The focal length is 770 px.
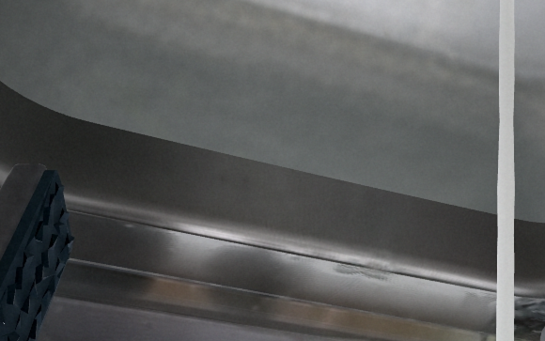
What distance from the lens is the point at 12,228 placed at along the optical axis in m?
0.13

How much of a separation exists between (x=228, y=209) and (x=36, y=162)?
10.0 cm

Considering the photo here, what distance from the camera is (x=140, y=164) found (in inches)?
16.13

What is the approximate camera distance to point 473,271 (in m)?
0.45

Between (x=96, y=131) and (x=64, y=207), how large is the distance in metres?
0.27

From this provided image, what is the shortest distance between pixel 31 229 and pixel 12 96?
279 millimetres

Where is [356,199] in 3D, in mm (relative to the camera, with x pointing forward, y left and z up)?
(446, -49, -17)

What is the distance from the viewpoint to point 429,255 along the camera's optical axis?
1.459 feet

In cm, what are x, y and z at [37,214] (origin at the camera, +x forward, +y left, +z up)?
(13.3, 4.0, -0.8)

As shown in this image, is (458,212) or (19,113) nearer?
(19,113)

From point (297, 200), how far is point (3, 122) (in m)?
0.16

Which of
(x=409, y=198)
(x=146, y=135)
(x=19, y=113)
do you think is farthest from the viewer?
(x=409, y=198)

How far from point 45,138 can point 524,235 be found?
0.943 feet

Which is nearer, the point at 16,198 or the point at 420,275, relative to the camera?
the point at 16,198

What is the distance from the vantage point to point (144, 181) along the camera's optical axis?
1.332ft

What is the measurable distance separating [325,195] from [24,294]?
32.1 cm

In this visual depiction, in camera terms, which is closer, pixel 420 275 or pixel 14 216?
pixel 14 216

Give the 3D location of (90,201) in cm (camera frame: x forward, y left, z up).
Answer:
(39.5, 9.2, -1.6)

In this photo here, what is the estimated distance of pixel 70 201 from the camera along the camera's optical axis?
0.39 metres

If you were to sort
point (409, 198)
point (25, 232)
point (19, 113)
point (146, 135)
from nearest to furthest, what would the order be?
point (25, 232), point (19, 113), point (146, 135), point (409, 198)

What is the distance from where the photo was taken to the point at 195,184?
416mm

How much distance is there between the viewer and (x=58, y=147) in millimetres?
397

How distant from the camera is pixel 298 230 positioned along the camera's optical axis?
1.391 feet
